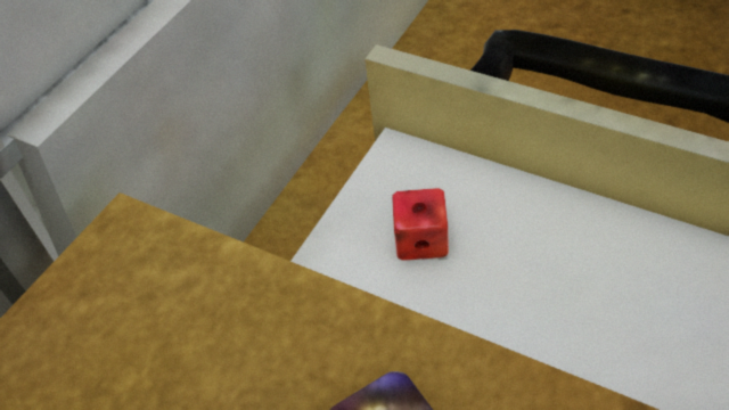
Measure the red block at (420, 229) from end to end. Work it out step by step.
Actual size ≈ 4.4 cm
Edges: (417, 190), (423, 258)
Apparent size = sqrt((423 - 417)^2 + (258 - 190)^2) = 68 px
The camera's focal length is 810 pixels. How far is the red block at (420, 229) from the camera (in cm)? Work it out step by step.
Distance = focal length * actual size / apparent size = 810 * 4.4 / 68 = 52.4 cm
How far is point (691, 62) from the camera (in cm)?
76.8
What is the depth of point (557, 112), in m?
0.51
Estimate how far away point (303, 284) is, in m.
0.38
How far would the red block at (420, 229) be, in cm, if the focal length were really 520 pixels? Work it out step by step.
Distance = focal length * actual size / apparent size = 520 * 4.4 / 68 = 33.6 cm
